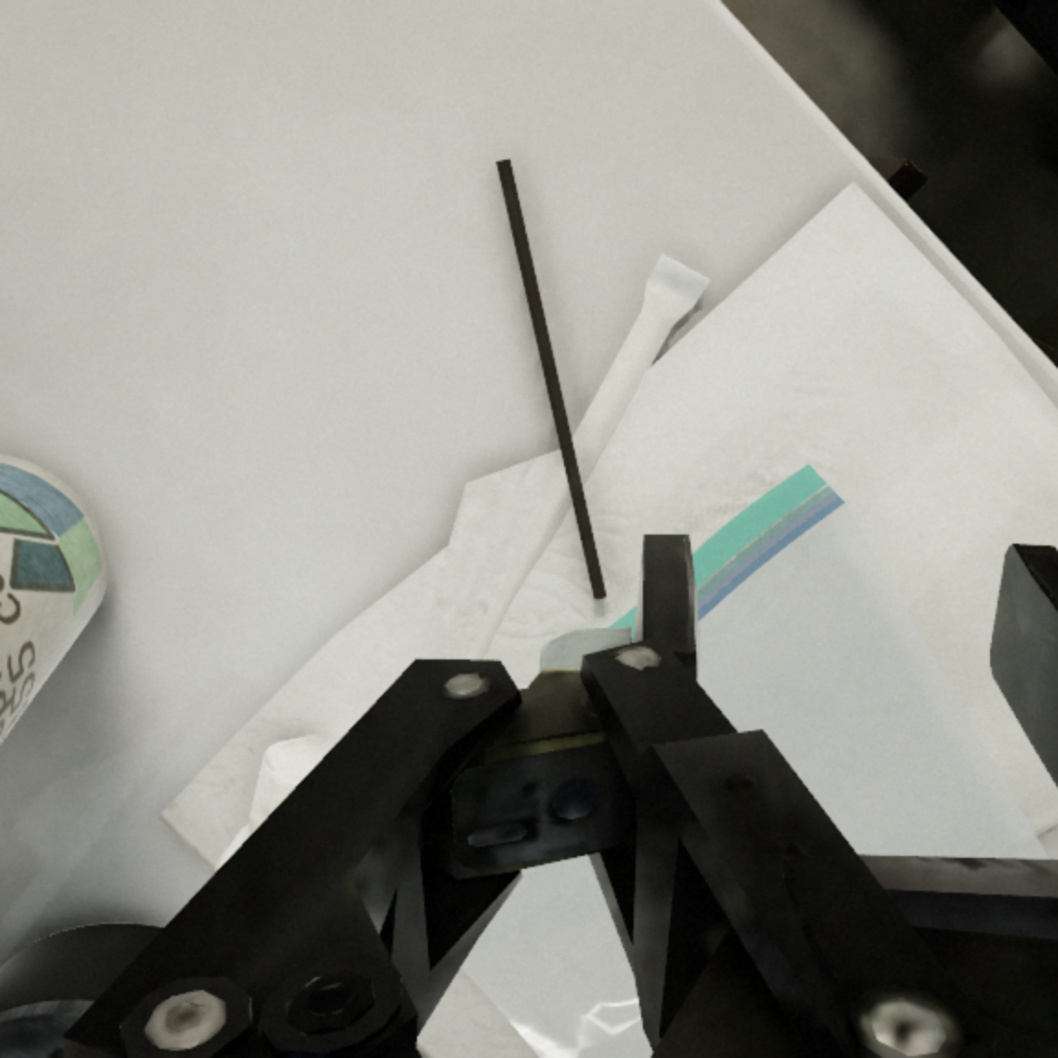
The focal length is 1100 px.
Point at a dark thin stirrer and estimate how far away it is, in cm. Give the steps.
Position in the image: (562, 423)
Edges: (502, 160), (601, 598)
Apparent size = sqrt((601 - 502)**2 + (598 - 160)**2) = 449 px
Physical size ~ 11.8 cm
Distance from the camera = focal length * physical size / apparent size = 1100 * 11.8 / 449 = 28.9 cm
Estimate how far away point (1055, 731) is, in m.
0.14
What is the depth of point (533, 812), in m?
0.12
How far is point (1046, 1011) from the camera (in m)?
0.08
